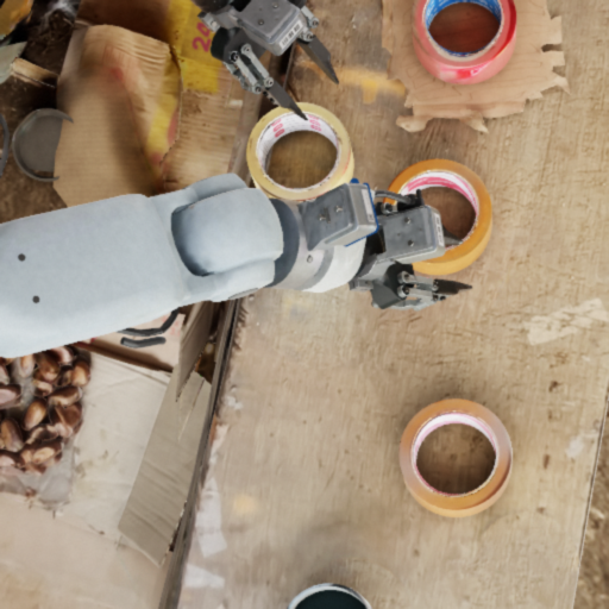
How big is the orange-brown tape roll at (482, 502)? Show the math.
True span ≈ 11.0 cm
Edges: (455, 398), (455, 517)
Span in the image = 517 - 398 = 119 px
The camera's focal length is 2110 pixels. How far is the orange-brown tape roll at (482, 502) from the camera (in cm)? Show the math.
Depth = focal length * true span / span in the image = 2110 * 11.0 / 119 = 195.0 cm
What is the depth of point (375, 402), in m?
2.006
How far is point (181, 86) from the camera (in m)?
2.378
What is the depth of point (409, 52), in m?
2.087
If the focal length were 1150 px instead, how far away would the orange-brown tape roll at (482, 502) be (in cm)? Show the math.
Depth = focal length * true span / span in the image = 1150 * 11.0 / 119 = 106.3 cm
